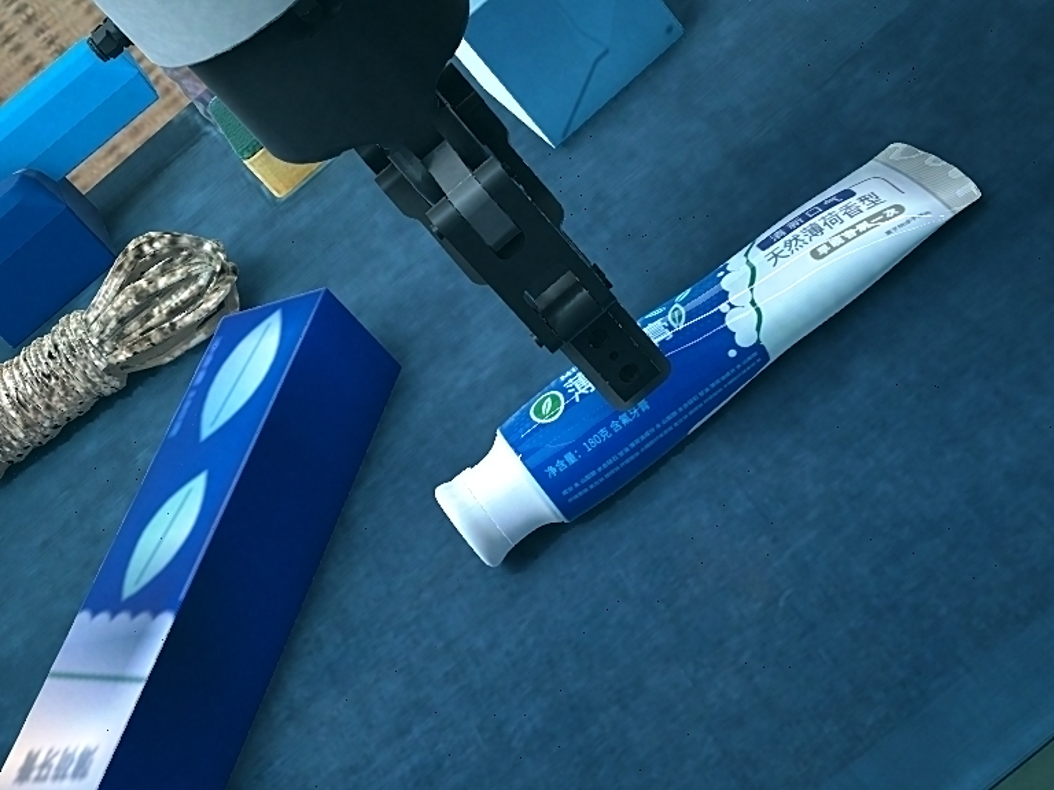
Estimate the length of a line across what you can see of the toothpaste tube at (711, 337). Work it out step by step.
True size ≈ 19.8 cm
Edge pixels: (460, 533), (941, 159)
Size in the image = √((941 − 460)² + (533 − 159)²) = 609 px
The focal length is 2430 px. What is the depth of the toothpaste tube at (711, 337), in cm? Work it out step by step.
Depth = focal length × true size ÷ size in the image = 2430 × 19.8 ÷ 609 = 79.0 cm
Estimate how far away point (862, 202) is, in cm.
77.7
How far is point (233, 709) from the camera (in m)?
0.82
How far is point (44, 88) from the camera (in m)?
1.14
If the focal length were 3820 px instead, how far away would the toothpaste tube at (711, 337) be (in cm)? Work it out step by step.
Depth = focal length × true size ÷ size in the image = 3820 × 19.8 ÷ 609 = 124.2 cm
